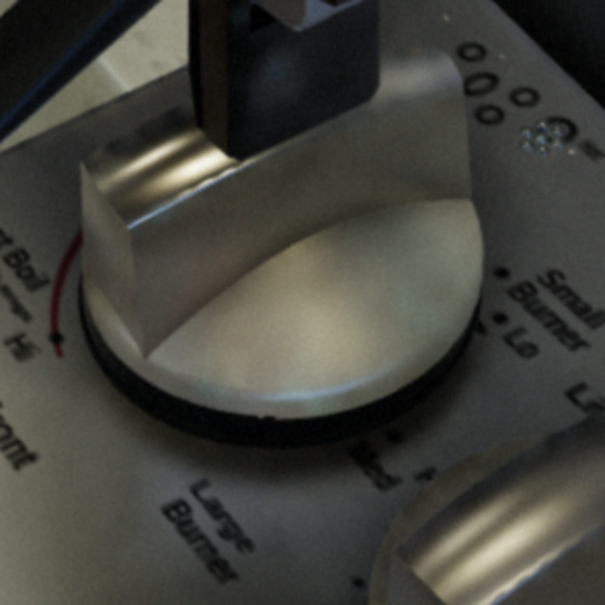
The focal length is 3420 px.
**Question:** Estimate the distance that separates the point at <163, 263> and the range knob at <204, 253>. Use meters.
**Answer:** Approximately 0.006 metres.

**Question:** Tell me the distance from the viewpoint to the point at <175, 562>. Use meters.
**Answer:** Approximately 0.430 metres.

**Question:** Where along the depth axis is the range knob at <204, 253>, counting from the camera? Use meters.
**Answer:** Approximately 0.431 metres.

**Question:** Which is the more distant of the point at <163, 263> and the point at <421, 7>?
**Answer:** The point at <421, 7>.

